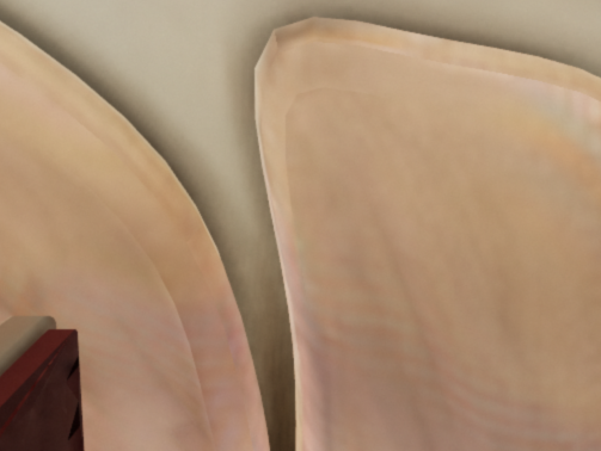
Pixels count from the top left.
depth at pixel (x=578, y=226) (centimeters)	12.4
closer to camera (pixel (x=195, y=442) vs pixel (x=550, y=91))	pixel (x=550, y=91)
the raw chicken located at (x=471, y=376) camera range (centimeters)	12.9
distance camera to pixel (x=178, y=304) (centimeters)	13.8
distance from camera to pixel (x=231, y=131) (centimeters)	14.2
